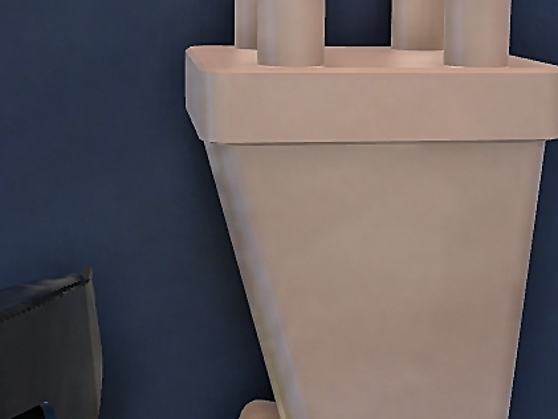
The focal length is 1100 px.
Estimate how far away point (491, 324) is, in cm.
12.2
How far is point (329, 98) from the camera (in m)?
0.111
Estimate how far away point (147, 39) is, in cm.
14.4
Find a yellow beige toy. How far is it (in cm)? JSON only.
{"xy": [357, 287], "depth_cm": 11.8}
